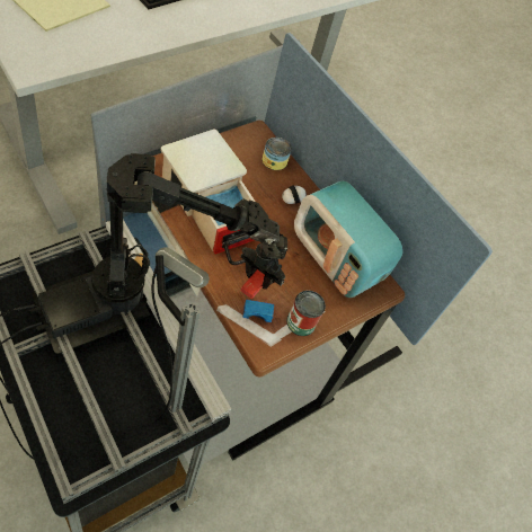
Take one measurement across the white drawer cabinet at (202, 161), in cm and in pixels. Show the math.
Actual size ≈ 17.4 cm
Edges: (162, 173), (233, 153)
Size in the image = √((233 − 162)² + (173 − 153)²) = 74 px
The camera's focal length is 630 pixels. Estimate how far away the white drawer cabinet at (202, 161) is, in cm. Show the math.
Depth = focal length × actual size ÷ size in the image = 630 × 17.4 ÷ 74 = 148.1 cm
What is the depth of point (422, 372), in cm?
199.6
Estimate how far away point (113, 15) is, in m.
1.761
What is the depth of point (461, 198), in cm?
248.7
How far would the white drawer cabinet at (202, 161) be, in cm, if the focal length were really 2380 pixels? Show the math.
Depth = focal length × actual size ÷ size in the image = 2380 × 17.4 ÷ 74 = 559.6 cm
